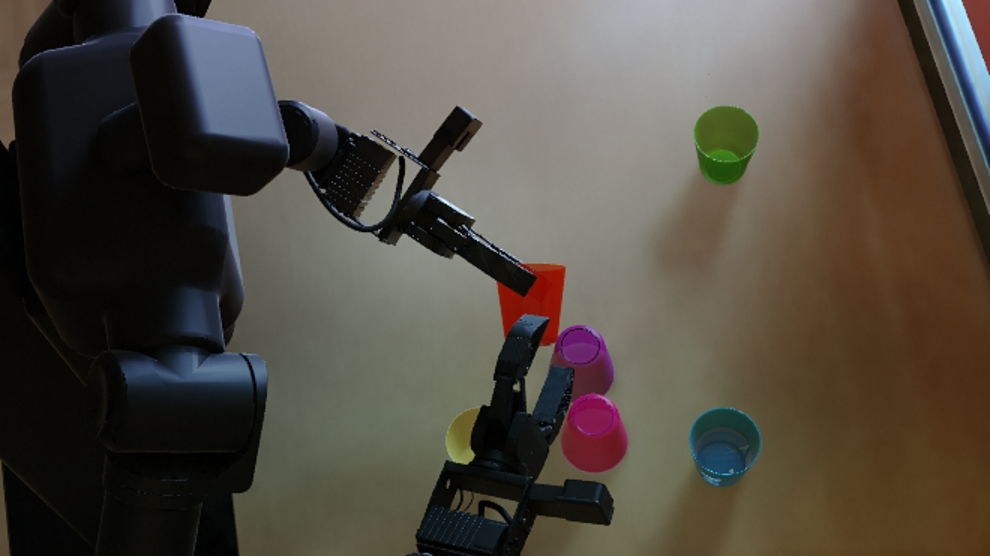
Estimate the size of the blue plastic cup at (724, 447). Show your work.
Real size ≈ 8.9 cm
Edge pixels: (724, 408), (724, 486)
Apparent size = 486 - 408 = 78 px
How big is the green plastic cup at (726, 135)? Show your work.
Real size ≈ 9.7 cm
Edge pixels: (726, 105), (726, 183)
Apparent size = 183 - 105 = 78 px
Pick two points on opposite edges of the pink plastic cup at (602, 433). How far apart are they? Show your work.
Real size ≈ 7.4 cm
Edge pixels: (561, 433), (626, 433)
Apparent size = 626 - 561 = 65 px
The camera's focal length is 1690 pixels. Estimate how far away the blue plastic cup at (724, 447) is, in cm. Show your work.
Distance = focal length * real size / apparent size = 1690 * 8.9 / 78 = 192.8 cm
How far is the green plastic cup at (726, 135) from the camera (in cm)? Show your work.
Distance = focal length * real size / apparent size = 1690 * 9.7 / 78 = 210.2 cm
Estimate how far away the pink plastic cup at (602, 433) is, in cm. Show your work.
Distance = focal length * real size / apparent size = 1690 * 7.4 / 65 = 192.4 cm
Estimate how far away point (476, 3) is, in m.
2.232
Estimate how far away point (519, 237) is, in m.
2.078
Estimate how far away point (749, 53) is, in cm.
215.6
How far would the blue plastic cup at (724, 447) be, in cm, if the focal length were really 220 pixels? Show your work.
Distance = focal length * real size / apparent size = 220 * 8.9 / 78 = 25.1 cm
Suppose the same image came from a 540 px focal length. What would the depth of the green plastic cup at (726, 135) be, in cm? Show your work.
Distance = focal length * real size / apparent size = 540 * 9.7 / 78 = 67.2 cm
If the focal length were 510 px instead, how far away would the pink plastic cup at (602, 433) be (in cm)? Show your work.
Distance = focal length * real size / apparent size = 510 * 7.4 / 65 = 58.1 cm
